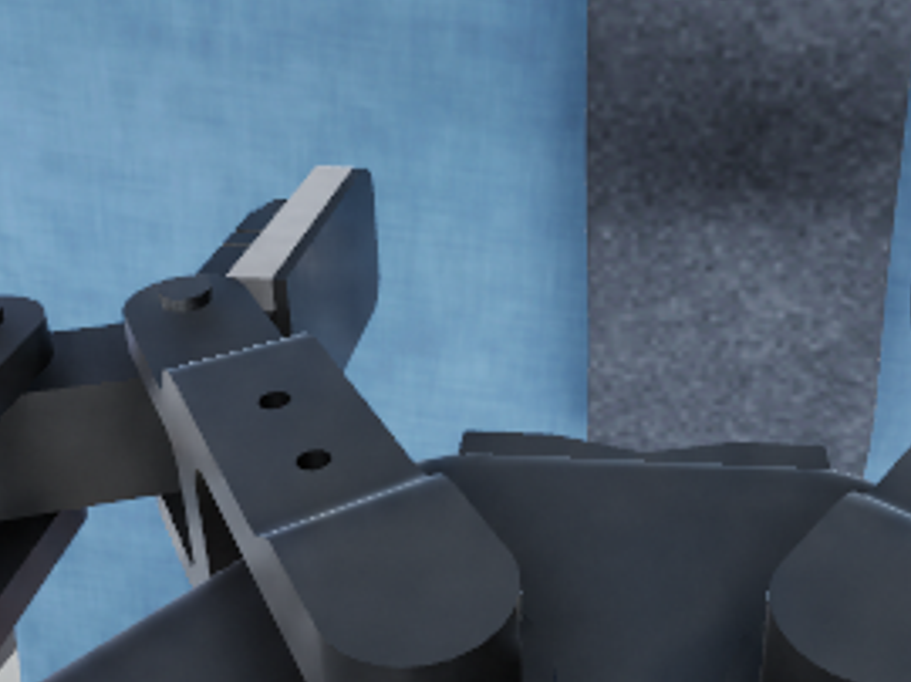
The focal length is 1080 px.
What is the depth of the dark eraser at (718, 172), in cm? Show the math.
Real size: about 5.3 cm
Edges: (587, 158), (896, 191)
Size in the image = sqrt((896 - 587)^2 + (191 - 158)^2) = 311 px
Depth = focal length * real size / size in the image = 1080 * 5.3 / 311 = 18.4 cm
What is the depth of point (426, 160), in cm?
21.4
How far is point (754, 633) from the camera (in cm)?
7.0
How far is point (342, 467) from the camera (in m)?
0.076
